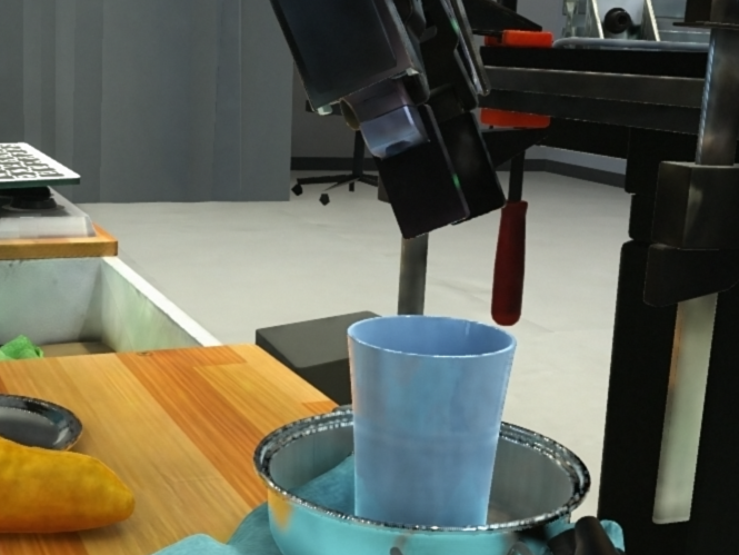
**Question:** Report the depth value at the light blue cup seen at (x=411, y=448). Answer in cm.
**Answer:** 31.4 centimeters

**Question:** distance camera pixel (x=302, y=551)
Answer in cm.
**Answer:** 30.8 centimeters

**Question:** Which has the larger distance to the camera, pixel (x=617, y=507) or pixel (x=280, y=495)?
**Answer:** pixel (x=617, y=507)

